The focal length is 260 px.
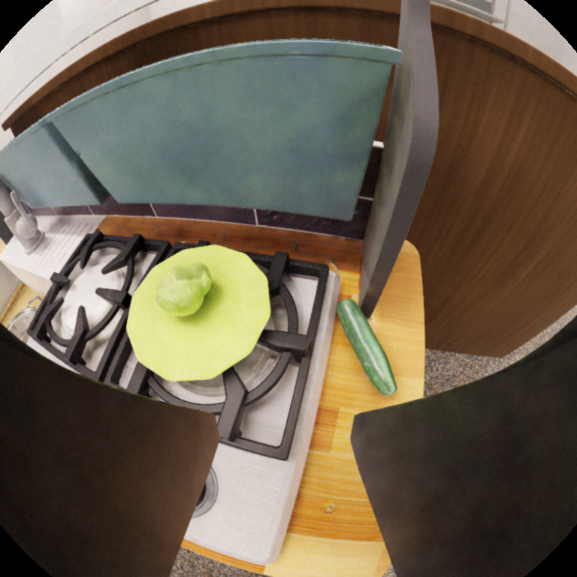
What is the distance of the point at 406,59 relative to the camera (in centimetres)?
7.7

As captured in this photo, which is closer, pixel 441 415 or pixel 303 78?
pixel 441 415

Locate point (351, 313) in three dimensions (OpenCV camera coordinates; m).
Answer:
(0.043, 0.017, 0.169)

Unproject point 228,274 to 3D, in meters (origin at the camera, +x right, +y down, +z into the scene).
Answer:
(-0.040, -0.009, 0.168)

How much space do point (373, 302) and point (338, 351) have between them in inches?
1.64

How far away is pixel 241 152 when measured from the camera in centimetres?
13.8

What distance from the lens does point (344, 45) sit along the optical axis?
0.067 metres

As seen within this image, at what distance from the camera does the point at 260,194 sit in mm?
171

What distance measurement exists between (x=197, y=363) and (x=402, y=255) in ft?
0.628

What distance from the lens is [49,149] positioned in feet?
0.458

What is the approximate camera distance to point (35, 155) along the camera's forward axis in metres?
0.144

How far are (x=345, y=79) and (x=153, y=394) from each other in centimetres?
20.9

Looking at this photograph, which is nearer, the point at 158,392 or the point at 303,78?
the point at 303,78

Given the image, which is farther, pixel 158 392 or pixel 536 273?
pixel 536 273

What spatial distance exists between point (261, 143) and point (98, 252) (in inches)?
8.66

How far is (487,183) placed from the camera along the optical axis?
256mm

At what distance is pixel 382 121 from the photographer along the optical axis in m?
0.244
